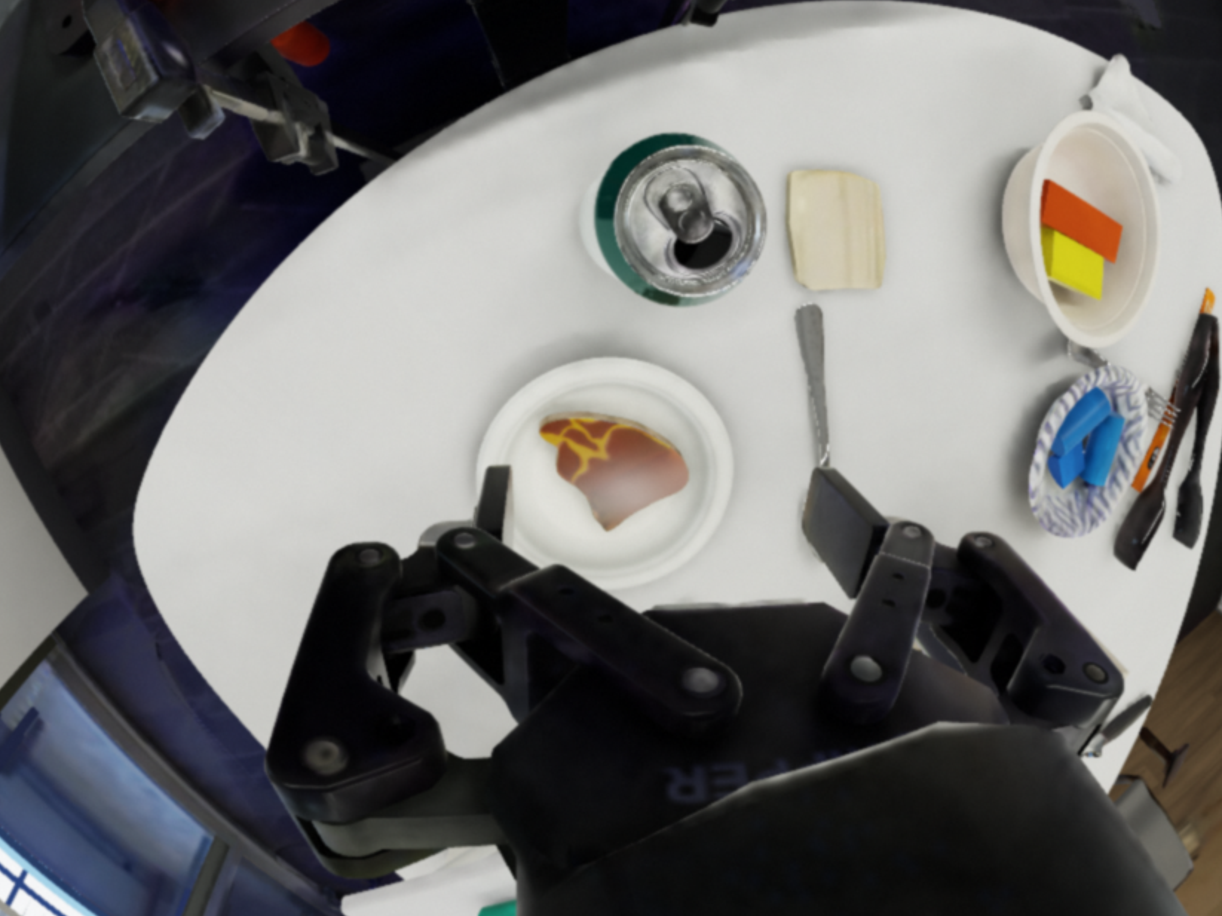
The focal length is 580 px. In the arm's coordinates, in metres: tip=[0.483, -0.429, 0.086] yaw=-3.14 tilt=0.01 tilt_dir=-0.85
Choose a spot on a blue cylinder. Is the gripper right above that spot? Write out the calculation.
Blue cylinder: at (1098, 449)
Where the gripper would land: (611, 360)
Offset right in the image: about 0.405 m
Offset up in the image: about -0.043 m
Image right, in the arm's axes = (cos(yaw), sin(yaw)) = (cos(-3.14), sin(-3.14)) = (-1.000, -0.002)
Image up, in the arm's axes = (-sin(yaw), cos(yaw)) = (0.002, -1.000)
Move = offset right * image right + offset up * image up = 0.405 * (-1.000, -0.002) + (-0.043) * (0.002, -1.000) = (-0.405, 0.042) m
Goal = tip + move = (0.483, -0.429) + (-0.405, 0.042) = (0.078, -0.387) m
Distance to move = sqrt((-0.405)^2 + 0.042^2) = 0.407 m
Lined up (within 0.02 m)? 0.407 >= 0.02, so no
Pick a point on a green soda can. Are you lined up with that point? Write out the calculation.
Green soda can: at (659, 230)
Where the gripper would land: (611, 360)
Offset right in the image: about 0.005 m
Offset up in the image: about 0.072 m
Image right, in the arm's axes = (cos(yaw), sin(yaw)) = (cos(-3.14), sin(-3.14)) = (-1.000, -0.002)
Image up, in the arm's axes = (-sin(yaw), cos(yaw)) = (0.002, -1.000)
Move = offset right * image right + offset up * image up = 0.005 * (-1.000, -0.002) + 0.072 * (0.002, -1.000) = (-0.005, -0.072) m
Goal = tip + move = (0.483, -0.429) + (-0.005, -0.072) = (0.478, -0.501) m
Distance to move = sqrt((-0.005)^2 + (-0.072)^2) = 0.072 m
Lined up (within 0.02 m)? 0.072 >= 0.02, so no
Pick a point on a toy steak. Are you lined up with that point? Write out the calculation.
Toy steak: at (639, 456)
Where the gripper would land: (611, 360)
Offset right in the image: about 0.019 m
Offset up in the image: about -0.056 m
Image right, in the arm's axes = (cos(yaw), sin(yaw)) = (cos(-3.14), sin(-3.14)) = (-1.000, -0.002)
Image up, in the arm's axes = (-sin(yaw), cos(yaw)) = (0.002, -1.000)
Move = offset right * image right + offset up * image up = 0.019 * (-1.000, -0.002) + (-0.056) * (0.002, -1.000) = (-0.019, 0.056) m
Goal = tip + move = (0.483, -0.429) + (-0.019, 0.056) = (0.464, -0.373) m
Distance to move = sqrt((-0.019)^2 + 0.056^2) = 0.059 m
Lined up (within 0.02 m)? 0.059 >= 0.02, so no
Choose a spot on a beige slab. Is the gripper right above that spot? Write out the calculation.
Beige slab: at (835, 210)
Where the gripper would land: (611, 360)
Offset right in the image: about 0.127 m
Offset up in the image: about 0.094 m
Image right, in the arm's axes = (cos(yaw), sin(yaw)) = (cos(-3.14), sin(-3.14)) = (-1.000, -0.002)
Image up, in the arm's axes = (-sin(yaw), cos(yaw)) = (0.002, -1.000)
Move = offset right * image right + offset up * image up = 0.127 * (-1.000, -0.002) + 0.094 * (0.002, -1.000) = (-0.127, -0.094) m
Goal = tip + move = (0.483, -0.429) + (-0.127, -0.094) = (0.356, -0.523) m
Distance to move = sqrt((-0.127)^2 + (-0.094)^2) = 0.158 m
Lined up (within 0.02 m)? 0.158 >= 0.02, so no
